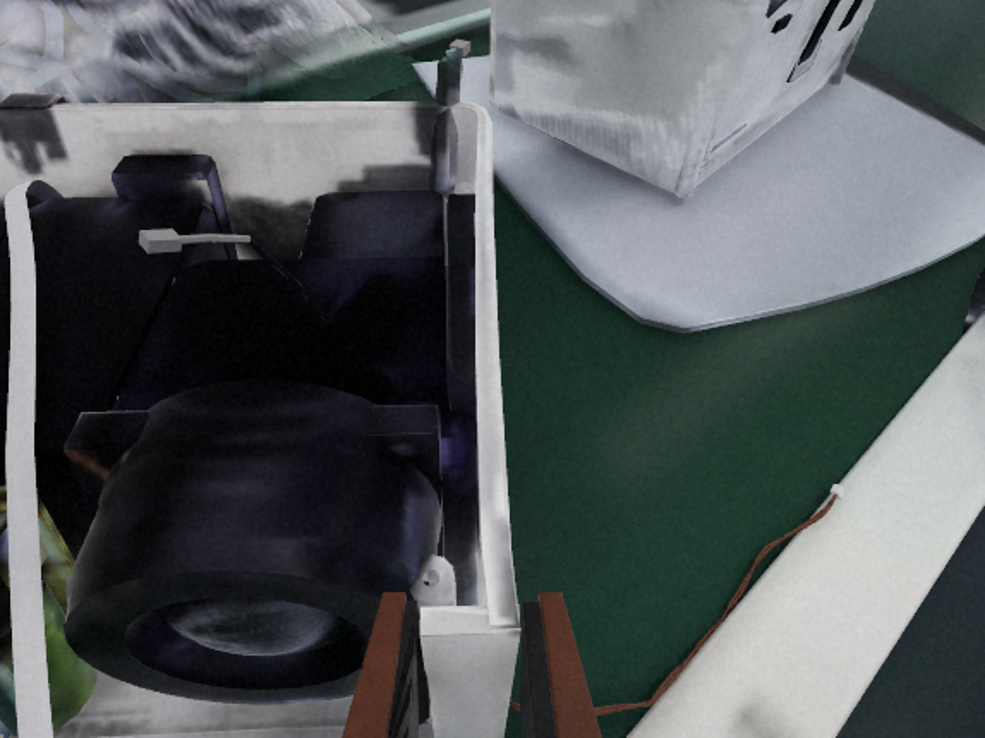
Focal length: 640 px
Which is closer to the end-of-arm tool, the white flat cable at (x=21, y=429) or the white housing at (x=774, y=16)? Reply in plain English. The hand is nearer to either the white flat cable at (x=21, y=429) or the white housing at (x=774, y=16), and that one is the white flat cable.
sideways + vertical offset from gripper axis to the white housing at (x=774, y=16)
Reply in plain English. To center the white housing at (x=774, y=16) on the tool axis, the gripper moves 14.8 cm to the right and 13.3 cm up.
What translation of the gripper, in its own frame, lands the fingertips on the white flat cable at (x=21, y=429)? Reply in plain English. The TCP reaches the white flat cable at (x=21, y=429) after a tool-frame translation of 10.5 cm to the left, 2.6 cm up and 3.7 cm forward.
